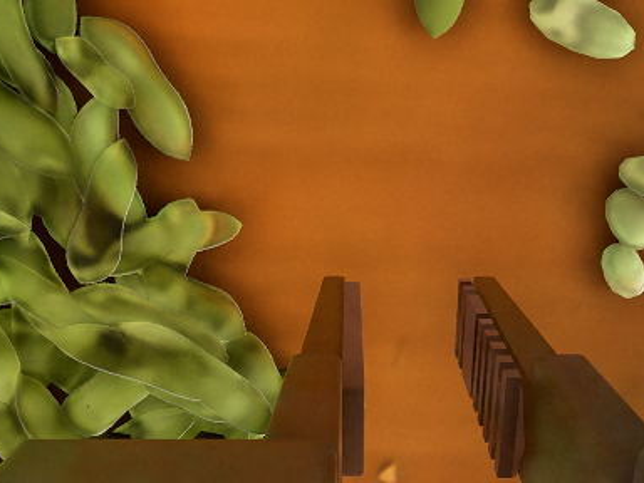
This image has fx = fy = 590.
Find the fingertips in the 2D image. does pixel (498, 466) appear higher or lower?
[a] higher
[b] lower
b
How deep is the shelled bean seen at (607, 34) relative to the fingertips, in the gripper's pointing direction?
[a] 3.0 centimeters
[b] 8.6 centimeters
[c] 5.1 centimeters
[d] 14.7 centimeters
a
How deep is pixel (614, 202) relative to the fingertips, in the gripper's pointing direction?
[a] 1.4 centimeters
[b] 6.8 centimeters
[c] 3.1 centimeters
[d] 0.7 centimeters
c
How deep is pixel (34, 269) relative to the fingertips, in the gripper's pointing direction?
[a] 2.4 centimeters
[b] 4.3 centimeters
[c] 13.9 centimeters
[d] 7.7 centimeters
a
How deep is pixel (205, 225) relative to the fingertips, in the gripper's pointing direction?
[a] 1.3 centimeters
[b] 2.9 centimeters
b
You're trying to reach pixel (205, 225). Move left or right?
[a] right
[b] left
b
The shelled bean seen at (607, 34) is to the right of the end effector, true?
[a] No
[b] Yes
b
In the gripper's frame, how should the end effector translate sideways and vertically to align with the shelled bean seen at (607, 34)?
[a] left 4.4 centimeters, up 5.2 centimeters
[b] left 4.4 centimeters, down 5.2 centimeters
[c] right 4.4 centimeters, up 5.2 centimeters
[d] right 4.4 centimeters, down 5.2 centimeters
c
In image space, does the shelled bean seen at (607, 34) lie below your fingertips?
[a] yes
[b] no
b
